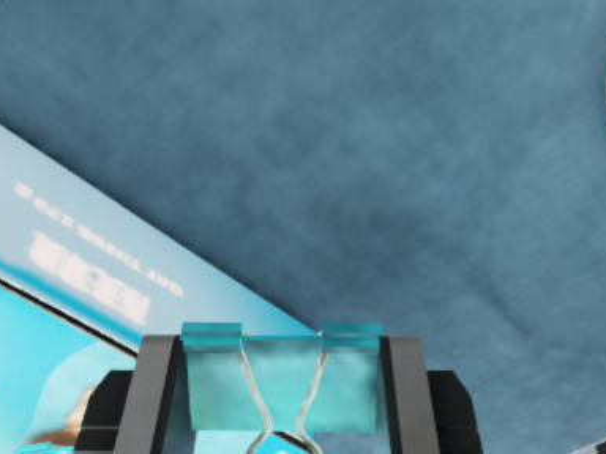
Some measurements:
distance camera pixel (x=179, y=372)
About 0.106m.
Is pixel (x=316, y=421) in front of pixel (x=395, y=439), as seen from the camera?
nope
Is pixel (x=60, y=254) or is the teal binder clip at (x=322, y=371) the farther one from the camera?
Pixel (x=60, y=254) sits farther back.
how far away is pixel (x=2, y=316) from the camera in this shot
About 0.167m.
